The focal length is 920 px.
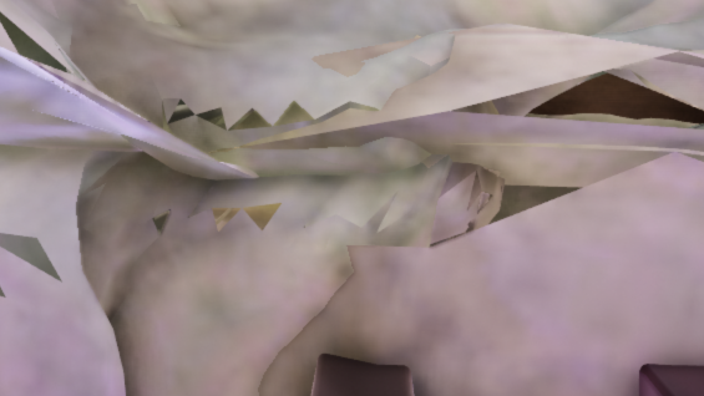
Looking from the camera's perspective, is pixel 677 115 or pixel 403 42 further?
pixel 677 115

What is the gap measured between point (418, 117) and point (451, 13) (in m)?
0.030

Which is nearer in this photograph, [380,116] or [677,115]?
[380,116]

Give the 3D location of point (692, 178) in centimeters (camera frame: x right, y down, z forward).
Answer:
(2.8, -0.2, 7.5)

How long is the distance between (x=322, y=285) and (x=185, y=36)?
2.5 cm

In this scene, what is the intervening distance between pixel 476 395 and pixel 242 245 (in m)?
0.023

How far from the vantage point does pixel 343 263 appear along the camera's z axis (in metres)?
0.075

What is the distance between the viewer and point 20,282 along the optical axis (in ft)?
0.199

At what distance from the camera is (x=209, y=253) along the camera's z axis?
3.05 inches

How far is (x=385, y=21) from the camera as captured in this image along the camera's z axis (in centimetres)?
8.9

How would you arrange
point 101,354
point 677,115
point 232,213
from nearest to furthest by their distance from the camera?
point 101,354
point 232,213
point 677,115

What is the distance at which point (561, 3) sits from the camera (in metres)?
0.105

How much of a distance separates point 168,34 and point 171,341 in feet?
0.086

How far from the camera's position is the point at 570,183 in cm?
9.2

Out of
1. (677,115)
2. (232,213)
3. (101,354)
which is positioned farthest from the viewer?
(677,115)

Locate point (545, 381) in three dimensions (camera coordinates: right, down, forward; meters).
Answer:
(0.015, 0.014, 0.072)

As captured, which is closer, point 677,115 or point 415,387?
point 415,387

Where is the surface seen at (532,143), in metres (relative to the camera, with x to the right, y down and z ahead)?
(0.015, -0.005, 0.079)

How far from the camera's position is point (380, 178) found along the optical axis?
7.9 centimetres

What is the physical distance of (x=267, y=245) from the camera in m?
0.077

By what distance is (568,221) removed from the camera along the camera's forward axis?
0.073m
